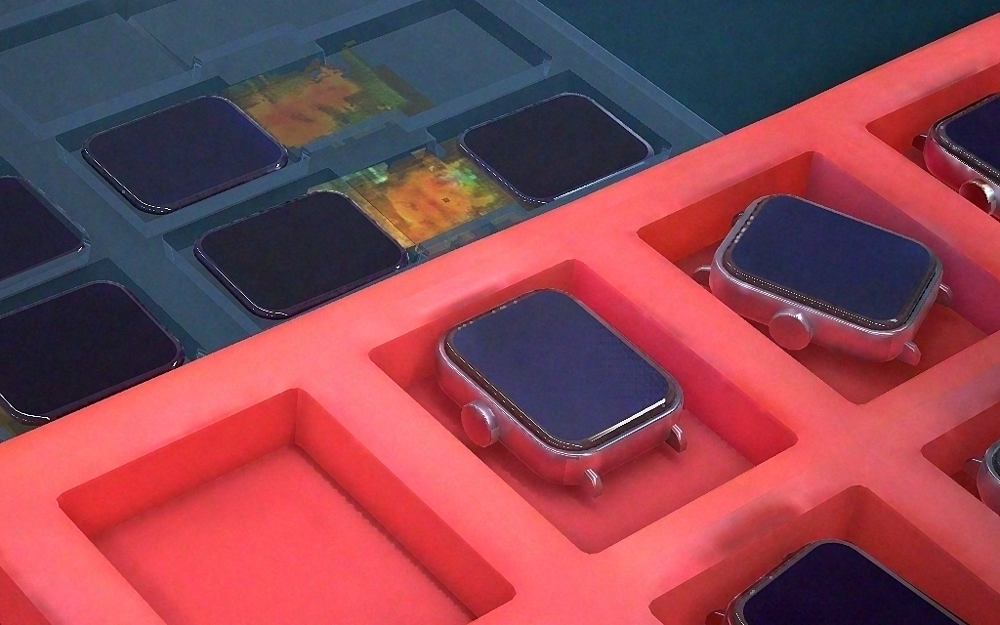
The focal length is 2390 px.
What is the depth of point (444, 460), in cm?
44.1
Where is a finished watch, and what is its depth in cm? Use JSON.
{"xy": [562, 431], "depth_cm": 45.3}
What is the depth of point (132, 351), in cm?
48.8
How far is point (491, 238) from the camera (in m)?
0.493
